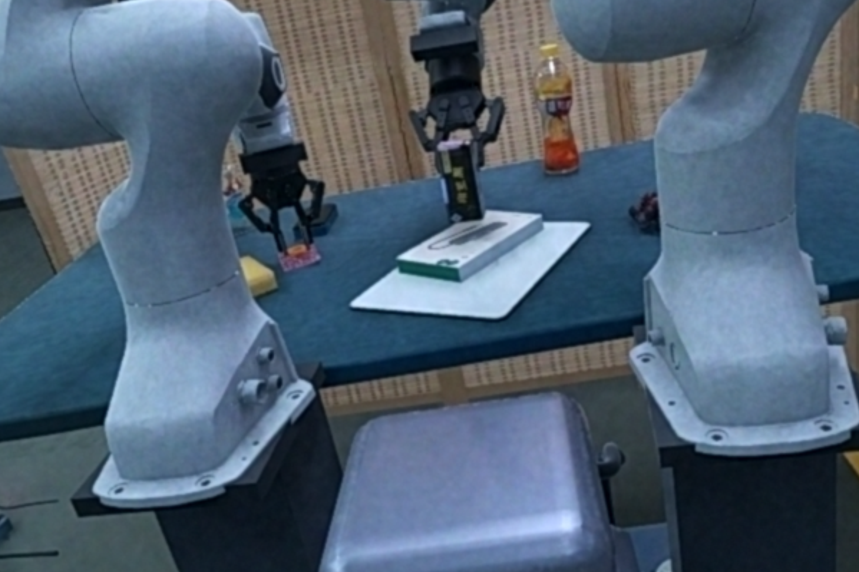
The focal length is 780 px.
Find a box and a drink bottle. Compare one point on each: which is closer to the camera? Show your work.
Box: pixel (465, 175), depth ≈ 103.4 cm
Drink bottle: pixel (558, 91), depth ≈ 132.6 cm
Depths: 103.4 < 132.6
Closer to the camera: box
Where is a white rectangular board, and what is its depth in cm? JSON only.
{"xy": [508, 293], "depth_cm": 94.7}
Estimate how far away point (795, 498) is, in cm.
70.1
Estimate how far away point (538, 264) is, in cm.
101.3
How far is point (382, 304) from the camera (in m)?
0.98
